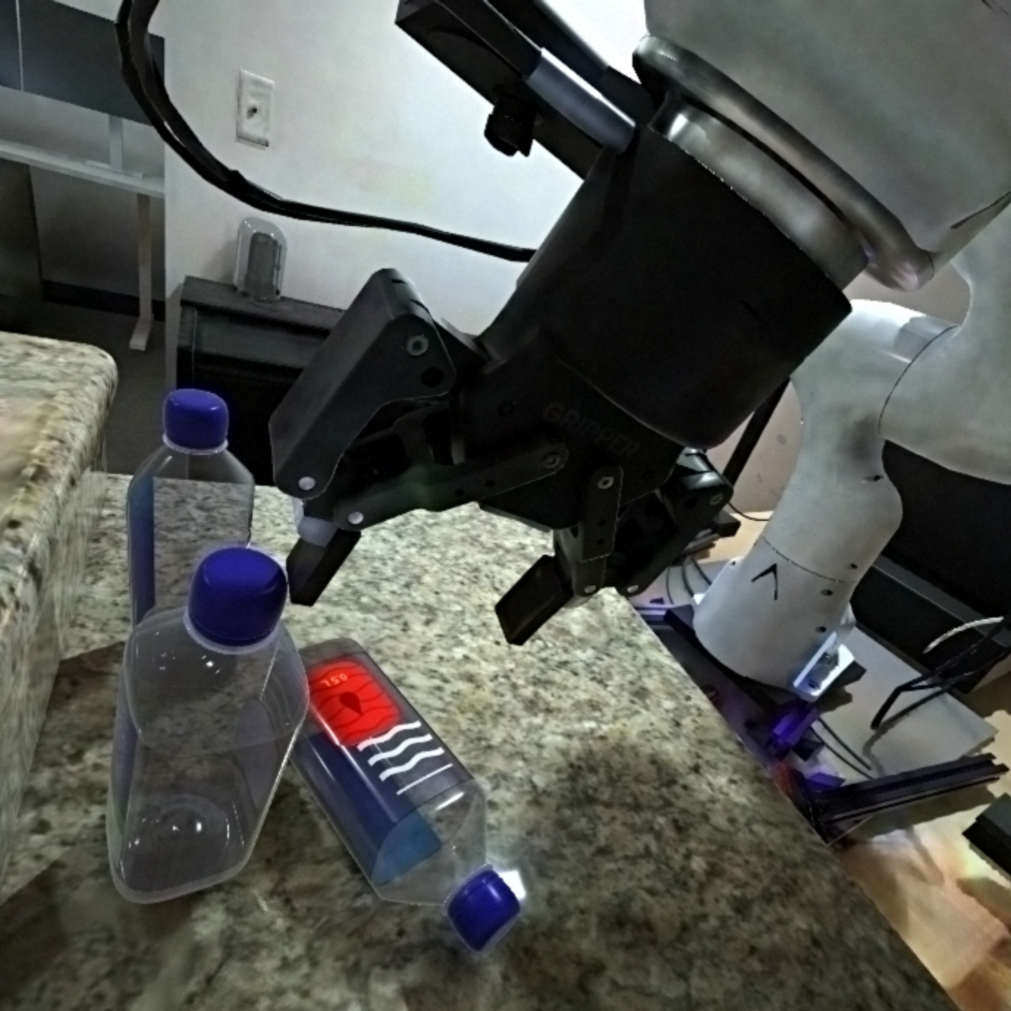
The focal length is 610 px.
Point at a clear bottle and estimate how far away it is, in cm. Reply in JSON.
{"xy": [226, 735], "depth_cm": 20.9}
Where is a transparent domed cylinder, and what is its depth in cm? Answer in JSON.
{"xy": [267, 282], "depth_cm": 143.6}
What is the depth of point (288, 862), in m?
0.310
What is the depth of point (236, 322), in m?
1.364
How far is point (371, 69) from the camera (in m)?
1.368
